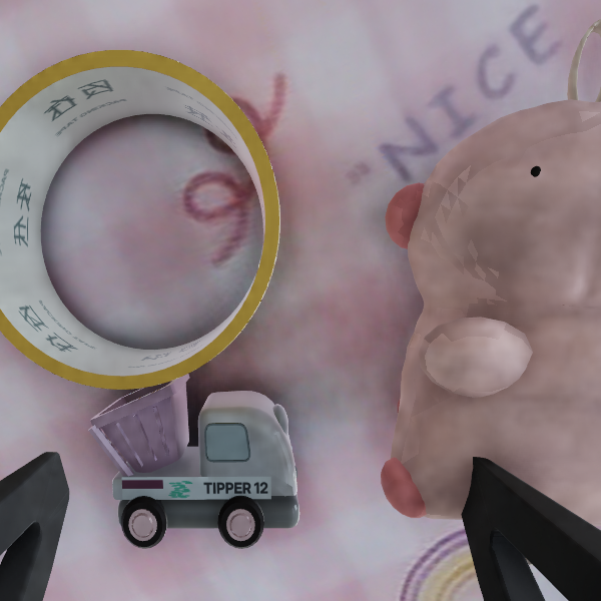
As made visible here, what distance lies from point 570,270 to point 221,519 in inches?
4.16

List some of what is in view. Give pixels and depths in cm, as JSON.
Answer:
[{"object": "grey toy truck", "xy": [244, 431], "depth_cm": 13.6}, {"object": "pink plush toy", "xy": [573, 314], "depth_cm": 10.4}, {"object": "yellow tape roll", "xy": [42, 115], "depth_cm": 12.8}]

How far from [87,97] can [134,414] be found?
0.090 meters

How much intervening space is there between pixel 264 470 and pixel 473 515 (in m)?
0.057

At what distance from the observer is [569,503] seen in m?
0.107

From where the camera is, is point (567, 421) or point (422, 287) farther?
point (422, 287)

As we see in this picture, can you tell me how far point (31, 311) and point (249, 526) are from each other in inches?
3.56

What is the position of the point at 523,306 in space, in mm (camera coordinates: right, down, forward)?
(45, 2, 107)

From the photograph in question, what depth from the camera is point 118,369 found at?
0.133 meters

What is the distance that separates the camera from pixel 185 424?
0.154 m

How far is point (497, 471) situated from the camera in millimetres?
99

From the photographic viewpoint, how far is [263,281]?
127 mm

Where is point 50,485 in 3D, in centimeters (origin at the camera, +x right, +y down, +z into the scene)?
(-5.4, 3.9, 9.5)

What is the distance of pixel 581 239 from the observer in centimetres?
9.9

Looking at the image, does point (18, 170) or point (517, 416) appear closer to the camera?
point (517, 416)

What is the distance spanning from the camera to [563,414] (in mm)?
99

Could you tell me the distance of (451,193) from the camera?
4.42 inches

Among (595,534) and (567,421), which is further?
(567,421)
